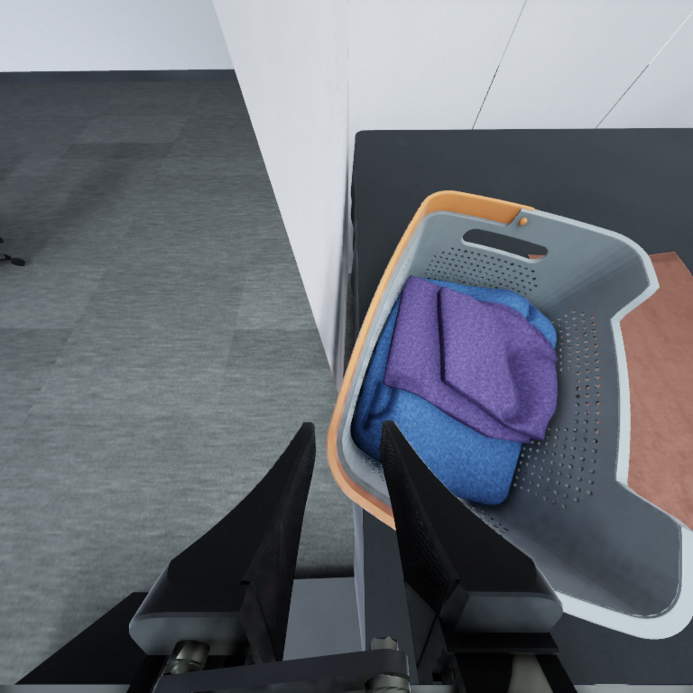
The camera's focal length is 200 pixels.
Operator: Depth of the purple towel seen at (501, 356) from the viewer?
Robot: 28.7 cm
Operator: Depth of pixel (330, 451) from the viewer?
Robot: 15.8 cm
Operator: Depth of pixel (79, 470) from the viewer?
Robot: 98.2 cm
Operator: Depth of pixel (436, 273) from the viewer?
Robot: 38.2 cm
